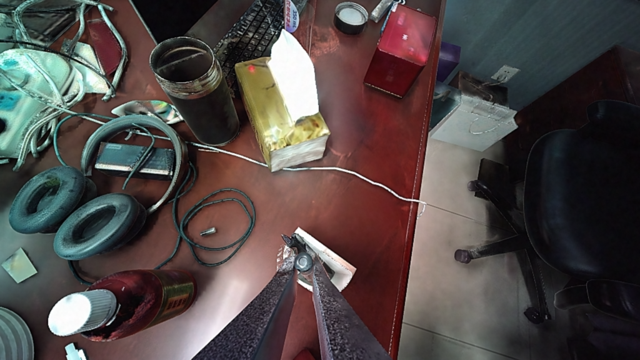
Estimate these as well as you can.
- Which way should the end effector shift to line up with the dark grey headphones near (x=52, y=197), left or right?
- I'd say left.
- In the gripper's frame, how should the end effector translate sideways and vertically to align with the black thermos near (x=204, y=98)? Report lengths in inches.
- You'd move 5.7in to the left and 1.7in up.
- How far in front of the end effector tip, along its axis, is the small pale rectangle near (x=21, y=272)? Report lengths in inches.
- It's 4.7in.
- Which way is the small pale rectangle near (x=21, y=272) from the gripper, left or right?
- I'm going with left.
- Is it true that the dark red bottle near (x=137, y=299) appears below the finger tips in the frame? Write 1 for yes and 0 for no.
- 1.
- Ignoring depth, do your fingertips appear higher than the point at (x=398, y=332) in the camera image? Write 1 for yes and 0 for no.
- 1.
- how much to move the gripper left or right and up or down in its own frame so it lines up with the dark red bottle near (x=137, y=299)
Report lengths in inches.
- It's 6.2in to the left and 3.8in down.
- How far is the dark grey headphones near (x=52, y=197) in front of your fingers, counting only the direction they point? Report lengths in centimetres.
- 17.3cm more.
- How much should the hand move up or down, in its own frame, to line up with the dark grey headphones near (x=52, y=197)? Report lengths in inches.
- It's 3.0in down.
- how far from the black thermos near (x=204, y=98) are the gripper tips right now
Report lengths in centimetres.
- Estimated at 27.7cm.
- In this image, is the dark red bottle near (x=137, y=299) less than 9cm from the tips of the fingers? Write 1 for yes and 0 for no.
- 0
